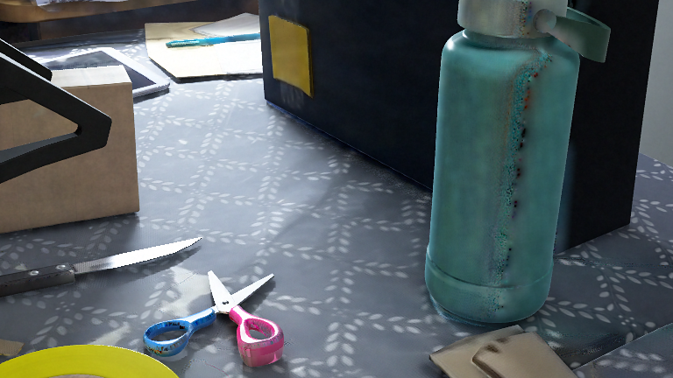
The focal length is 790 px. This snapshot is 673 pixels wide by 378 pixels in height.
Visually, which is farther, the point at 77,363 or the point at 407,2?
the point at 407,2

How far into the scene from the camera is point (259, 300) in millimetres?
601

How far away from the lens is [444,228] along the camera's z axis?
1.842 ft

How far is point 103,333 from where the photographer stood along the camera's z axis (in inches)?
21.93

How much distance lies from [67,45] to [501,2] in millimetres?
765

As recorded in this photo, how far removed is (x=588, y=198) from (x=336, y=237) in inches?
8.46

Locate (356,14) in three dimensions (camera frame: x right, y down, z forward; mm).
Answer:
(19, -169, 767)

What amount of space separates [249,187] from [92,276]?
7.82 inches

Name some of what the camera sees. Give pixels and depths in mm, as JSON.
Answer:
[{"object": "teal water bottle", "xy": [496, 85], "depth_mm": 494}, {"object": "cream paper folder", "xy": [185, 56], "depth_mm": 1066}, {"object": "black handled knife", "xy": [20, 286], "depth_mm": 594}, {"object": "yellow note", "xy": [290, 53], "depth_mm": 876}]

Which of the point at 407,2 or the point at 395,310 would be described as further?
the point at 407,2

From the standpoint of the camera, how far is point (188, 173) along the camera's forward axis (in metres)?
0.80

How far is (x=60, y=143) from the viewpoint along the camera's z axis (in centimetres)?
35.4

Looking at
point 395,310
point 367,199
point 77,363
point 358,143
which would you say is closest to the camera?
point 77,363

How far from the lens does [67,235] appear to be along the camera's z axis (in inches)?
27.02

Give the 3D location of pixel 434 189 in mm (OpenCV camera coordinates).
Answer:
(70, 0, 571)

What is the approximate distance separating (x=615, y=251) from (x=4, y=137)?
519 mm

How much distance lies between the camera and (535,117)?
1.647 feet

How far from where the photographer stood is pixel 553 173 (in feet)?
1.74
